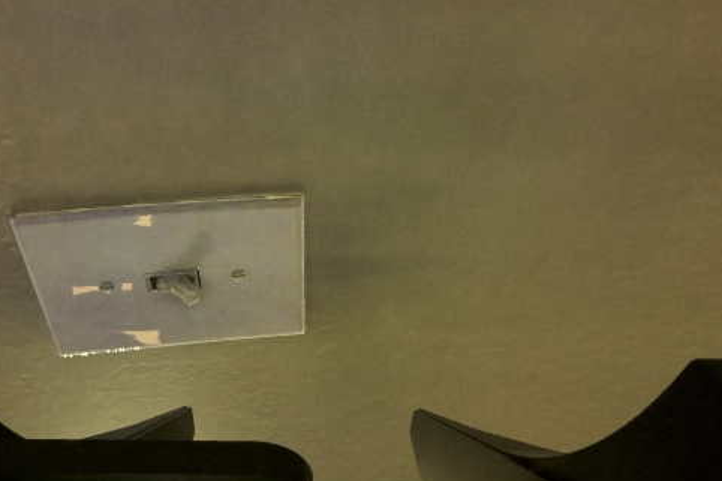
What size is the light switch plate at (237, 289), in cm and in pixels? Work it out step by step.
Real span ~ 12.2 cm
Edges: (33, 285), (304, 264)
Apparent span = sqrt((304 - 33)**2 + (285 - 264)**2) = 272 px
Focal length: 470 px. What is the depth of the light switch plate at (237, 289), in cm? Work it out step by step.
Distance = focal length * real span / apparent span = 470 * 12.2 / 272 = 21.1 cm
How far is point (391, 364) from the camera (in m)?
0.27
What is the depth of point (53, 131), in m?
0.18
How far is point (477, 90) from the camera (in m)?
0.20
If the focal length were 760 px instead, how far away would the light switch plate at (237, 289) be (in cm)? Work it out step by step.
Distance = focal length * real span / apparent span = 760 * 12.2 / 272 = 34.1 cm
